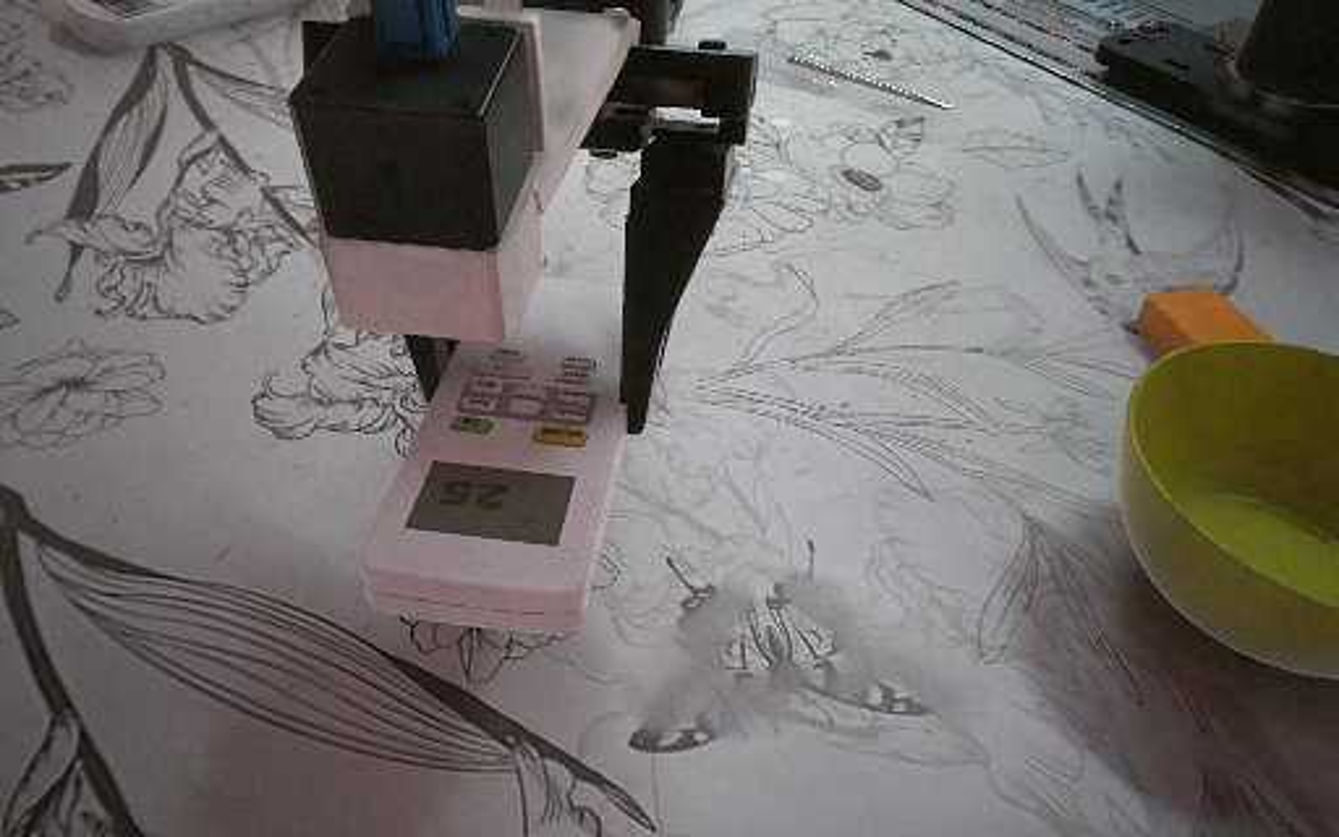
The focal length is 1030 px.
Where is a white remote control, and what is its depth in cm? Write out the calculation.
Pixel: (495, 508)
Edges: (418, 429), (616, 475)
Size in pixels = sqrt((616 - 418)^2 + (475 - 429)^2) = 203 px
True size ≈ 5.2 cm
Depth = focal length * true size / size in pixels = 1030 * 5.2 / 203 = 26.4 cm
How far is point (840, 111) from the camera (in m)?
0.549
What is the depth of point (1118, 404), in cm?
38.1
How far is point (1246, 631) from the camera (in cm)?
27.1
